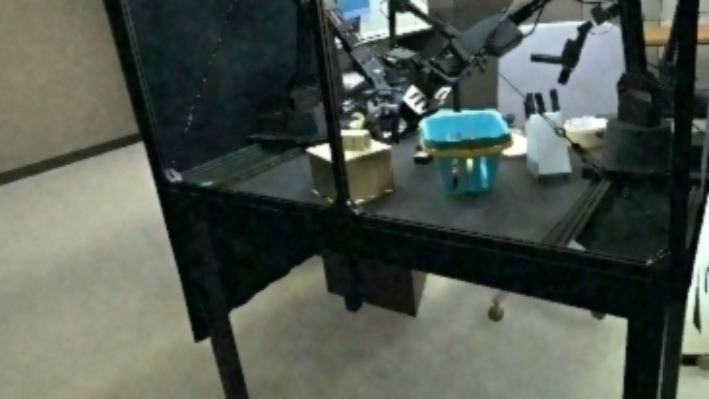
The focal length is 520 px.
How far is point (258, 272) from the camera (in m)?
1.788
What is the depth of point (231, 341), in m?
1.554
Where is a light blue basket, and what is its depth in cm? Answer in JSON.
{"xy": [483, 128], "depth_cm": 126.3}
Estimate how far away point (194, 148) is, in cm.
149.2
